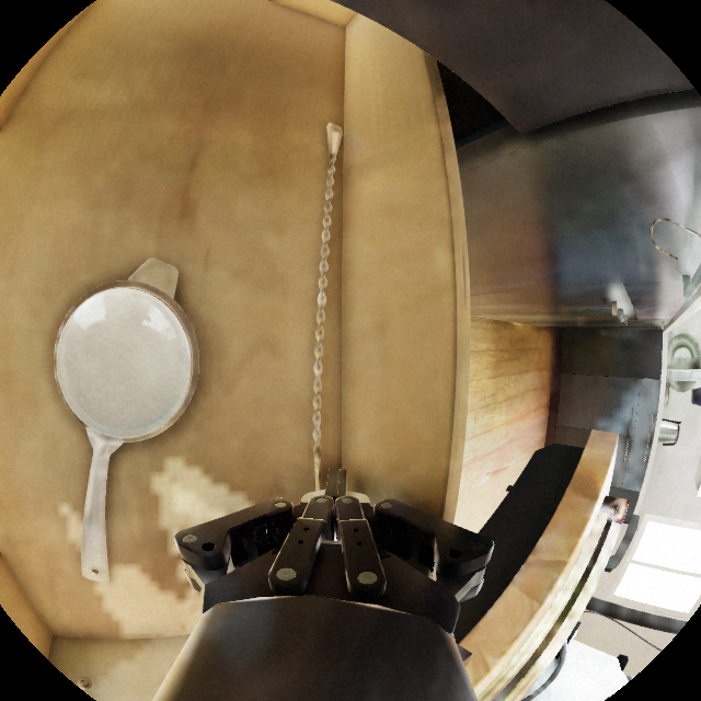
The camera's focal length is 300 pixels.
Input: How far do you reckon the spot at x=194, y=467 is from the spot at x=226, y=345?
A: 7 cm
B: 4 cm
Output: A
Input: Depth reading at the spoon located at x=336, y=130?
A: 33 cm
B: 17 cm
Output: B
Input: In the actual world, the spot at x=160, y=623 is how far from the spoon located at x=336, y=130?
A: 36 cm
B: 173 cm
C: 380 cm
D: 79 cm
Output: A
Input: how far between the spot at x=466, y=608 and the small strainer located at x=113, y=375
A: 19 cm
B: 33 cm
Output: B
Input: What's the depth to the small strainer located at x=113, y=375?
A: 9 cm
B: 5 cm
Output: A
